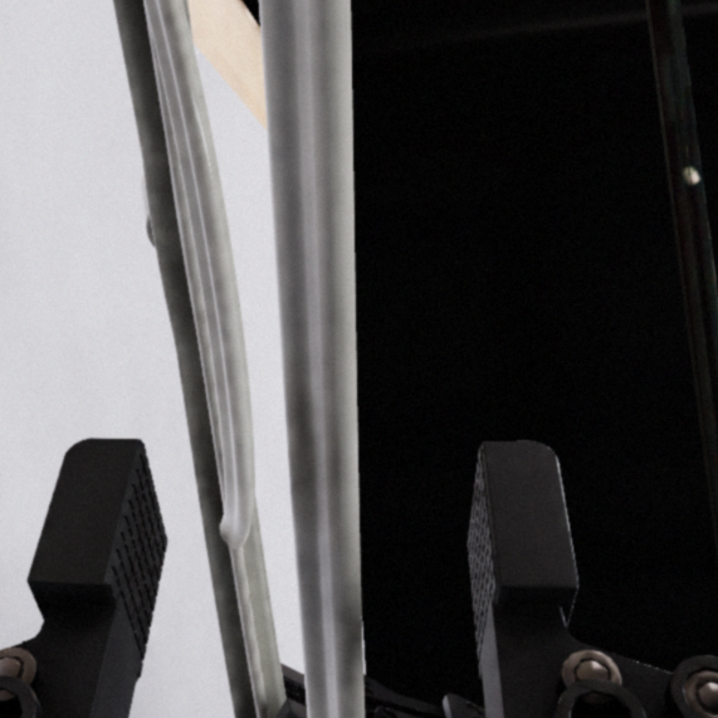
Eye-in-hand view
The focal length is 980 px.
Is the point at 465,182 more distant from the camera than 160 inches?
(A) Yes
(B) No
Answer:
(B)
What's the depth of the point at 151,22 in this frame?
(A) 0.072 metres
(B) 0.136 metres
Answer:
(B)
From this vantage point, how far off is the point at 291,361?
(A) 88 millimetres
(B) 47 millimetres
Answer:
(A)
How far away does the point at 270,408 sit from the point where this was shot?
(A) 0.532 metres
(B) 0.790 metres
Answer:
(A)
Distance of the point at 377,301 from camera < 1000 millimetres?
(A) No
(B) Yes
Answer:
(A)
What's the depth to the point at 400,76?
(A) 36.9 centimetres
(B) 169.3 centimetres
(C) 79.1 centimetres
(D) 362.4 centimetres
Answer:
(B)
